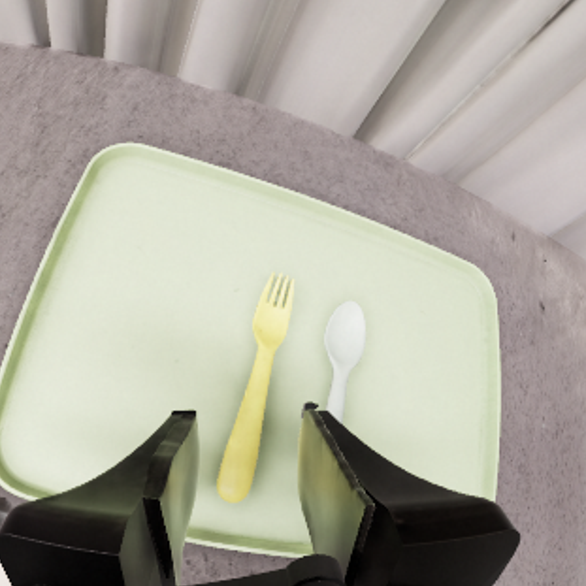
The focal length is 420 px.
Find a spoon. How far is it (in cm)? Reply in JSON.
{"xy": [340, 325], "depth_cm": 30.6}
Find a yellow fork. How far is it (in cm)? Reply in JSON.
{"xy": [244, 455], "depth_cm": 24.8}
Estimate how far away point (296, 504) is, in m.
0.255
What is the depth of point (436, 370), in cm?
32.2
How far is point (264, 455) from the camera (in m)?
0.262
